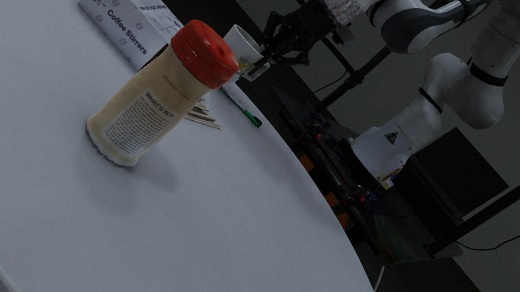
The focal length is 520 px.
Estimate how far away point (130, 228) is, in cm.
51.8
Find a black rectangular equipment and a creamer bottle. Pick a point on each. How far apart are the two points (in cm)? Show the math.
Black rectangular equipment: pixel (450, 180), depth ~ 222.0 cm
Creamer bottle: pixel (118, 134), depth ~ 55.9 cm
Difference across the image ~ 106.9 cm
Depth difference = 222.0 - 55.9 = 166.1 cm
Straight-line distance = sqrt(difference across the image**2 + depth difference**2) = sqrt(106.9**2 + 166.1**2) = 197.5 cm
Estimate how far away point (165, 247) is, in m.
0.543
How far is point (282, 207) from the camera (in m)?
0.905
